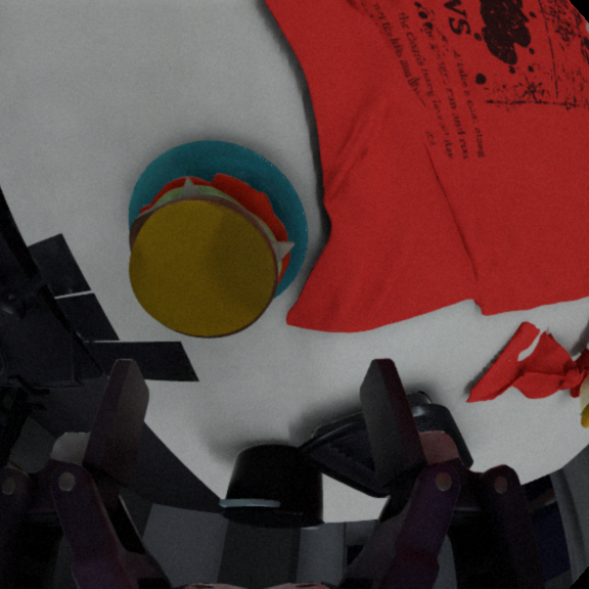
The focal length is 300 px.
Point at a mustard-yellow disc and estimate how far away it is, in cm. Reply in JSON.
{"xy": [180, 246], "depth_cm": 11.2}
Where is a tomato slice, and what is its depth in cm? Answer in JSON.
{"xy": [234, 186], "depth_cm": 12.5}
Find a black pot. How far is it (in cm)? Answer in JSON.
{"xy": [266, 479], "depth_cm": 25.9}
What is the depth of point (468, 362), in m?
0.199
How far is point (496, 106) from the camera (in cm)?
9.2
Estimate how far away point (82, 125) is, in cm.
13.2
